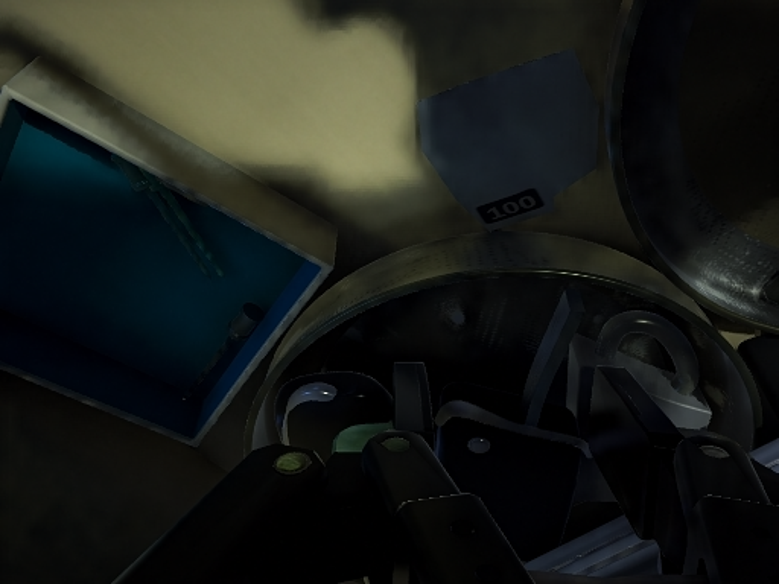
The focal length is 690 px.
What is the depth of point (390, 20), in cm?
13.3
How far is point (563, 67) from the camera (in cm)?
13.6
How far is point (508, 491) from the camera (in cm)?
18.0
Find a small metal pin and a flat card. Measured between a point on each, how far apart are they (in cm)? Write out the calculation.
Small metal pin: at (242, 327), depth ≈ 17.1 cm
Flat card: at (531, 145), depth ≈ 14.7 cm
Offset in the image plane ≈ 7.7 cm
Depth offset = 17.1 − 14.7 = 2.4 cm
Distance = √(offset in the image plane² + depth offset²) = √(7.7² + 2.4²) = 8.1 cm
